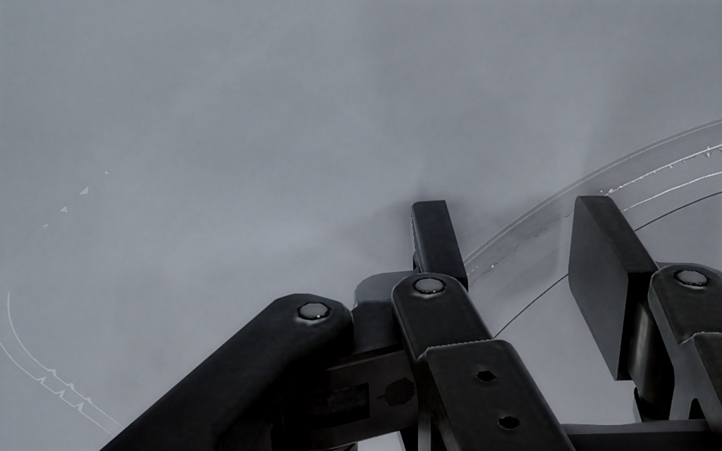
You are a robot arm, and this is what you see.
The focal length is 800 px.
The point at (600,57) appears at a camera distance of 16 centimeters.
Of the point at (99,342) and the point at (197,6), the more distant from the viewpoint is the point at (99,342).
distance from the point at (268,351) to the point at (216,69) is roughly 7 centimeters
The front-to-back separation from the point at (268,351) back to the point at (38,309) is 6 centimeters.
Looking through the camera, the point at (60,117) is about 15 centimeters away.
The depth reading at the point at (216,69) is 15 centimeters.
